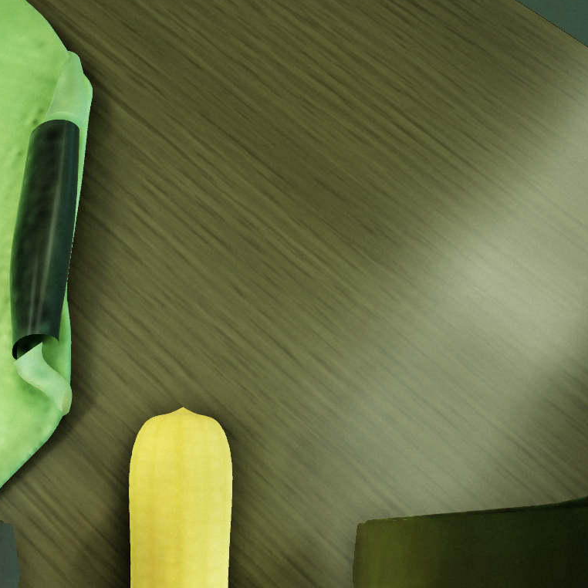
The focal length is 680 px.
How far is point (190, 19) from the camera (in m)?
0.16
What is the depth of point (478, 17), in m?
0.16
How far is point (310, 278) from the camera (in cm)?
14.0
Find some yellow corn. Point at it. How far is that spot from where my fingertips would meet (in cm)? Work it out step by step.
Where the fingertips would meet: at (185, 547), depth ≈ 10.9 cm
Yellow corn: at (162, 495), depth ≈ 11.0 cm
Ahead = object depth − fingertip depth = 11.0 − 10.9 = 0.1 cm
Right of the fingertips ≈ -0.4 cm
Down from the fingertips ≈ -0.8 cm
Distance = √(ahead² + right² + down²) = √(0.1² + (-0.4)² + (-0.8)²) = 0.9 cm
